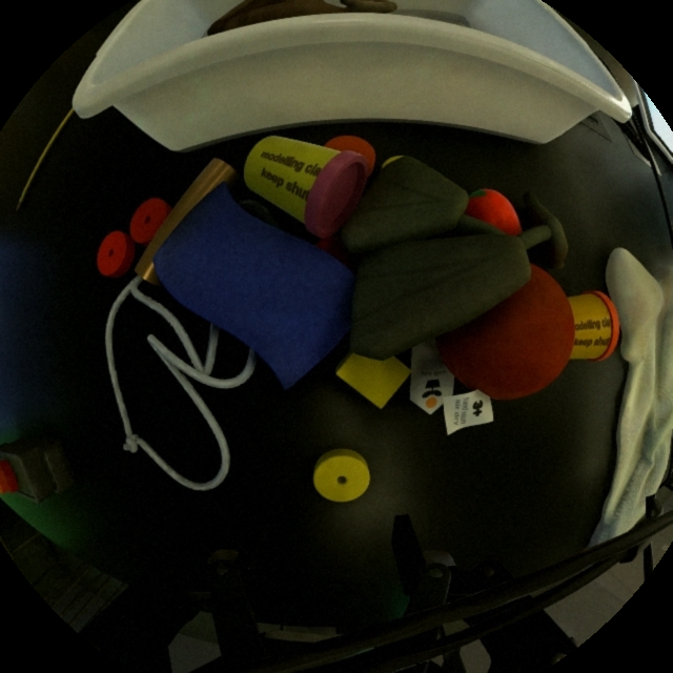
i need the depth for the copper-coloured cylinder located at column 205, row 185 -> 13.3 cm
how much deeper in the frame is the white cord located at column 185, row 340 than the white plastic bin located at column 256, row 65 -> 6.6 cm
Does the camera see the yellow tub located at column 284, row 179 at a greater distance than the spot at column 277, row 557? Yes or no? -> no
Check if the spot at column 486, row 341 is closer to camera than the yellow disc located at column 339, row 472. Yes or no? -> yes
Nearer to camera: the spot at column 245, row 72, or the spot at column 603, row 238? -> the spot at column 245, row 72
